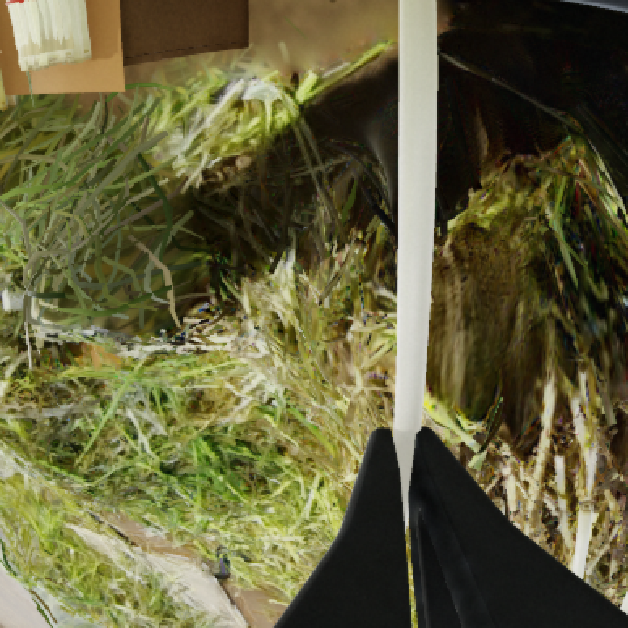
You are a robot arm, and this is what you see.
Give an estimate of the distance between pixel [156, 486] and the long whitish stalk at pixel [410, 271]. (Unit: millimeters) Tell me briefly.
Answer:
Around 740mm.
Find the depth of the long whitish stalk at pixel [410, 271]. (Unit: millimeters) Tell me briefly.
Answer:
Depth: 69mm.
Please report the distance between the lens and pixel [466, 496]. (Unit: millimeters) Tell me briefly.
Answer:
63mm, roughly.
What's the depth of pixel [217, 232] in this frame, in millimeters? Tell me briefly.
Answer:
521mm, roughly.
